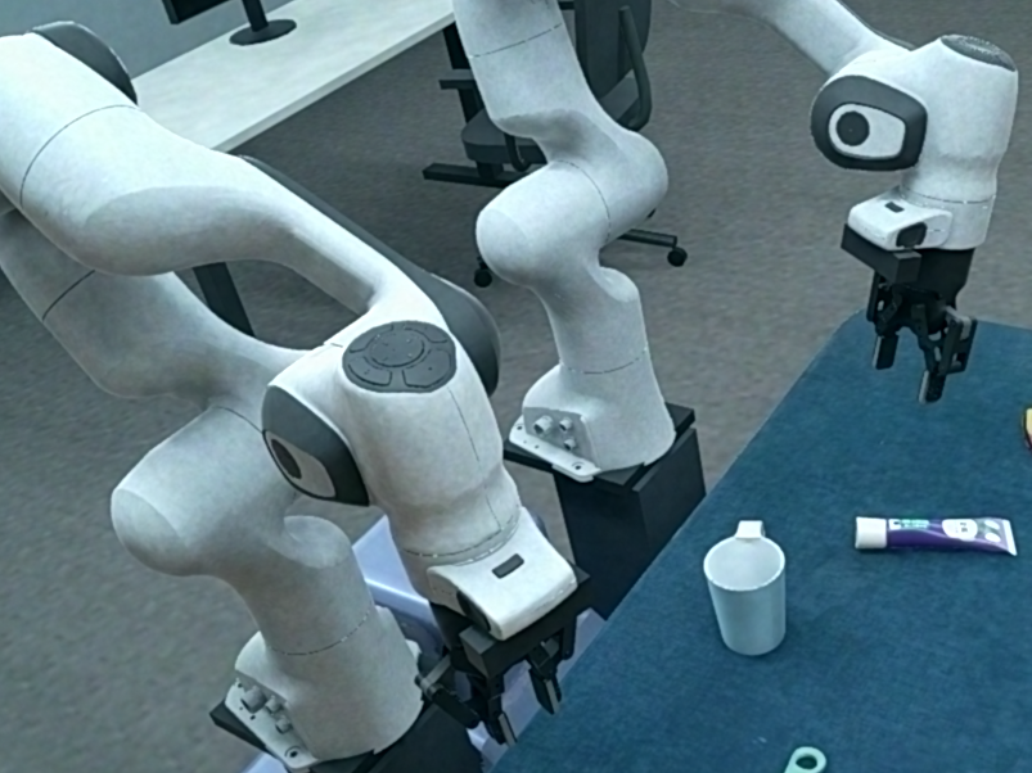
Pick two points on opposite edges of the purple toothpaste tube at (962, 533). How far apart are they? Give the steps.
Actual span: about 13.8 cm
Edge pixels: (885, 530), (1011, 536)
Apparent span = sqrt((1011 - 885)^2 + (536 - 530)^2) = 126 px
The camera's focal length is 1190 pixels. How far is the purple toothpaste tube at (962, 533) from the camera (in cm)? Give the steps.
Depth = focal length * actual span / apparent span = 1190 * 13.8 / 126 = 130.3 cm
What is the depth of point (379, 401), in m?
0.698
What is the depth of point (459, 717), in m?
0.857
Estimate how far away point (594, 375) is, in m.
1.435
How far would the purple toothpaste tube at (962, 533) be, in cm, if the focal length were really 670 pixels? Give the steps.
Depth = focal length * actual span / apparent span = 670 * 13.8 / 126 = 73.4 cm
